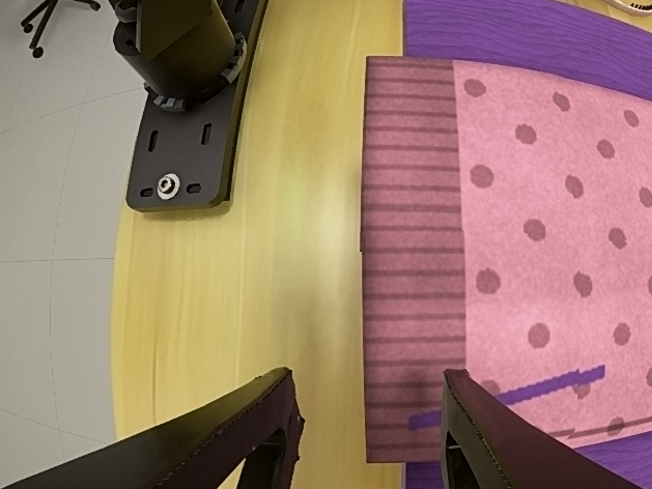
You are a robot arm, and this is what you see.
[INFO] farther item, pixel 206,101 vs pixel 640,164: pixel 206,101
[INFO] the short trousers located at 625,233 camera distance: 0.104 m
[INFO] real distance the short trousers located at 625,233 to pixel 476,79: 0.080 m
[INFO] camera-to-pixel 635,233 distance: 0.103 m
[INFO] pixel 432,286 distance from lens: 0.110 m
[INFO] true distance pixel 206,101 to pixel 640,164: 0.237 m
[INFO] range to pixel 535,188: 0.111 m
